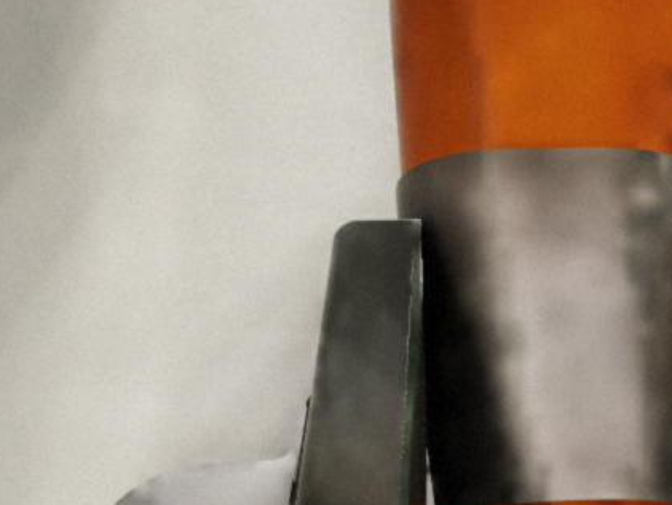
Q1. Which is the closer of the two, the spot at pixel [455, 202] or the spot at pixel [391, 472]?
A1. spot at pixel [391, 472]

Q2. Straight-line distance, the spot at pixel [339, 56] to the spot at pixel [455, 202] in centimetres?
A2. 5.8

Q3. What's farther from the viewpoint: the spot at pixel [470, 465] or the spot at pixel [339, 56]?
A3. spot at pixel [339, 56]

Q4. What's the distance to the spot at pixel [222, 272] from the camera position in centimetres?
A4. 15.8

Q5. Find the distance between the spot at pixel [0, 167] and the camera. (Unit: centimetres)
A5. 16.3

